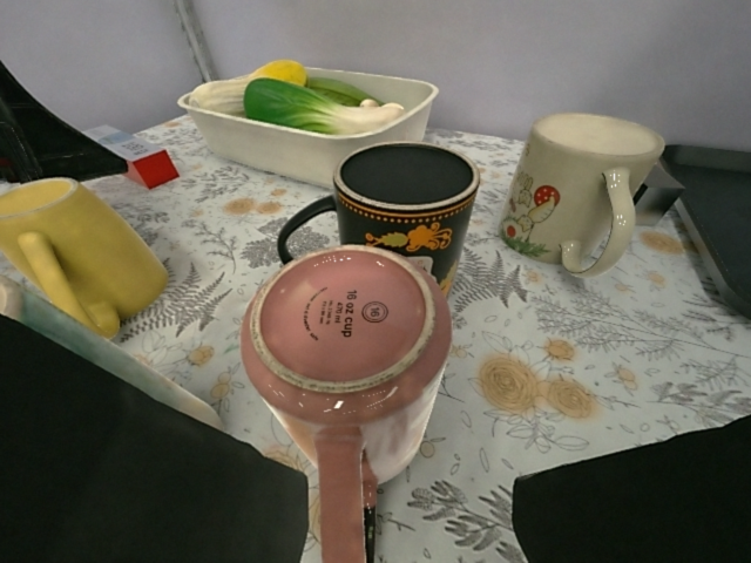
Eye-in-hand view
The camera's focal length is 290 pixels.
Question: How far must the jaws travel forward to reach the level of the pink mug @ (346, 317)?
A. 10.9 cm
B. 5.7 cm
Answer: B

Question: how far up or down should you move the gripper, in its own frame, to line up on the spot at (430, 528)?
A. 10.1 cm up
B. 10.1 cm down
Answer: B

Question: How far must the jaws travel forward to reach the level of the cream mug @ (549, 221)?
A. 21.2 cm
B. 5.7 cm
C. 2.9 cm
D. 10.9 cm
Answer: A

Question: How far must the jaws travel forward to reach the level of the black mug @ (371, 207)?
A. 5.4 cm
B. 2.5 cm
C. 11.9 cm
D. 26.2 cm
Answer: C

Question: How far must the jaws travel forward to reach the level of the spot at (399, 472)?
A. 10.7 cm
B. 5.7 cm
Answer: A

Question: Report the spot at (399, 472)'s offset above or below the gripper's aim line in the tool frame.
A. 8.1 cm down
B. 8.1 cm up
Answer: A

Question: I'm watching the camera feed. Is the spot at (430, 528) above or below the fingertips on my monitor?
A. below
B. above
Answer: A

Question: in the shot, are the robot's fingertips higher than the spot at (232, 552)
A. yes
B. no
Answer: A

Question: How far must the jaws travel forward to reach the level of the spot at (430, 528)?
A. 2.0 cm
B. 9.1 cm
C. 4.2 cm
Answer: B

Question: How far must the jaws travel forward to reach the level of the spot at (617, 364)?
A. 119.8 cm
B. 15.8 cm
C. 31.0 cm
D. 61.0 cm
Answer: B

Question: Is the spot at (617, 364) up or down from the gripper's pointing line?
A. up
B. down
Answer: B

